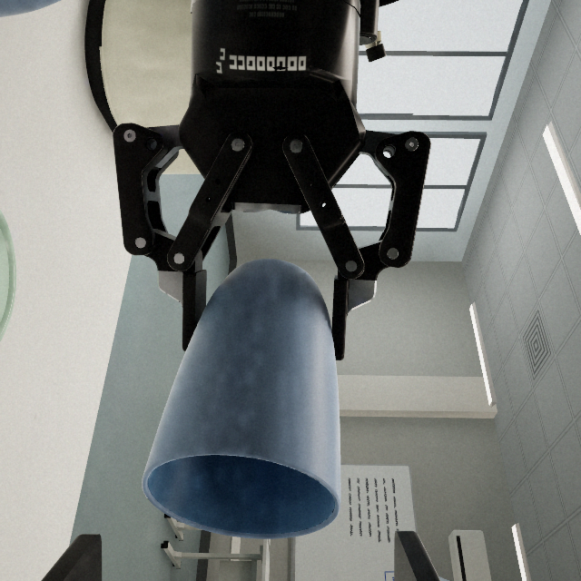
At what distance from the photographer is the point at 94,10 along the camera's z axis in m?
0.577

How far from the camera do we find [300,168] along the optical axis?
257 millimetres

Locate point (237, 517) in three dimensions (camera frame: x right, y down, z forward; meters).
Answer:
(-0.023, 0.099, 0.258)

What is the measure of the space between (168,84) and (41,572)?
1.477ft

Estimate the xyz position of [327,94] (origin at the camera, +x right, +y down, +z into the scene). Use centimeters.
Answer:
(1.6, -8.4, 25.7)

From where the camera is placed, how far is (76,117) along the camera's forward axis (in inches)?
21.87

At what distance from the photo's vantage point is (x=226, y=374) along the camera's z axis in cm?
22.4

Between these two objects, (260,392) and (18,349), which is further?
(18,349)

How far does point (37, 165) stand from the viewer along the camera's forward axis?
474 mm

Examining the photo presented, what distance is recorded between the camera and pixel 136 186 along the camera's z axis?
268mm

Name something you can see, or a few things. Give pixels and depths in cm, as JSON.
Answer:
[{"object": "blue cup", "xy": [273, 418], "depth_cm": 21.1}]

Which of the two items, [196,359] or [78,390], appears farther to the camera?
[78,390]

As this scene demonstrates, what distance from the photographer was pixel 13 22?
0.431 meters

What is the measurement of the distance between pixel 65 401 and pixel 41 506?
0.091 m

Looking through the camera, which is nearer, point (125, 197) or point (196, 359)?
point (196, 359)

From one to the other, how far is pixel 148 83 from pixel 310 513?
1.538ft

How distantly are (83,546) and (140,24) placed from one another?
53.2cm

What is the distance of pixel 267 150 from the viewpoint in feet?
0.864
